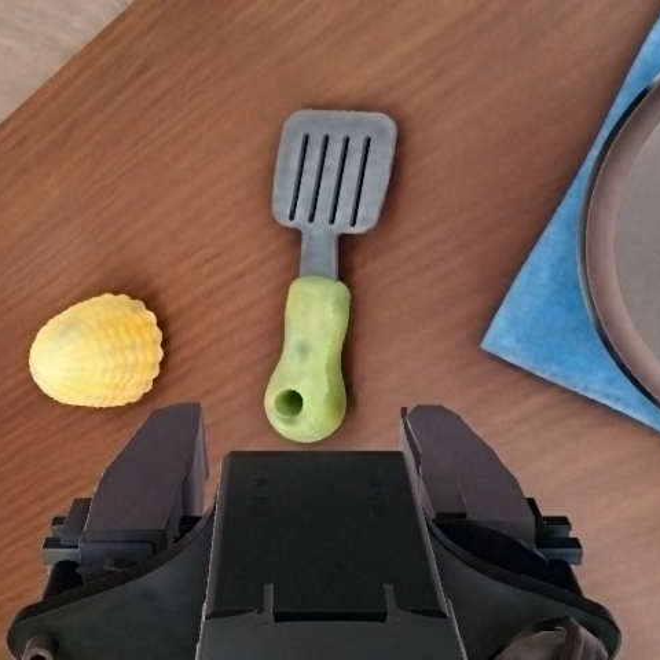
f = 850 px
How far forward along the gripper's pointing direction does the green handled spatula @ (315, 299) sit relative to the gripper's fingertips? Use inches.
Around 1.6 in forward.
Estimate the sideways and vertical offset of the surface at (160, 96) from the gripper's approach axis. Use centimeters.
The in-plane displacement from the gripper axis to the surface at (160, 96) amounts to 4.3 cm left and 6.2 cm up.
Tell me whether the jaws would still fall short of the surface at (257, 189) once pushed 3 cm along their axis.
yes
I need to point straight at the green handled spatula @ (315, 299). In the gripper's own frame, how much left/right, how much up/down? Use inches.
The gripper should go 0.2 in right and 0.7 in up.
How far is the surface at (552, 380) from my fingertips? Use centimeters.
That's about 6.6 cm.
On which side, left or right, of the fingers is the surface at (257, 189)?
Left, as far as I can tell.
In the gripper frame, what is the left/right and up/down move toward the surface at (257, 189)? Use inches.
To line the gripper up with the surface at (257, 189) in its own frame, it should move 0.5 in left and 1.6 in up.
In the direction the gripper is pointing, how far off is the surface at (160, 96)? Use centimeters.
10.2 cm or so.
